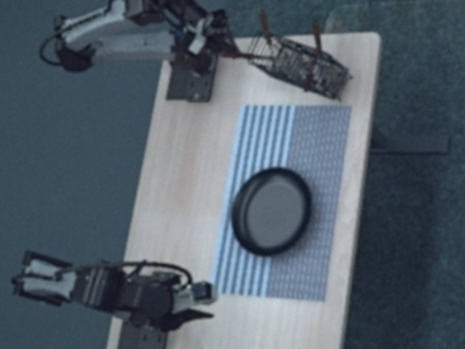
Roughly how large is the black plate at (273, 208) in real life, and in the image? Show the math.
Real size ≈ 20.9 cm
Edge pixels: (251, 253), (292, 170)
Apparent size = √((292 − 251)² + (253 − 170)²) = 93 px
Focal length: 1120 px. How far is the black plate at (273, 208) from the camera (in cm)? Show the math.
Distance from the camera = focal length × real size / apparent size = 1120 × 20.9 / 93 = 251.7 cm
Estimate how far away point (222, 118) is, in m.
2.717
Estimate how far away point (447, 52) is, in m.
3.265
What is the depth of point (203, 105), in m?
2.756
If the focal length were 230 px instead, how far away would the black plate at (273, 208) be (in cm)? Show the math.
Distance from the camera = focal length × real size / apparent size = 230 × 20.9 / 93 = 51.7 cm
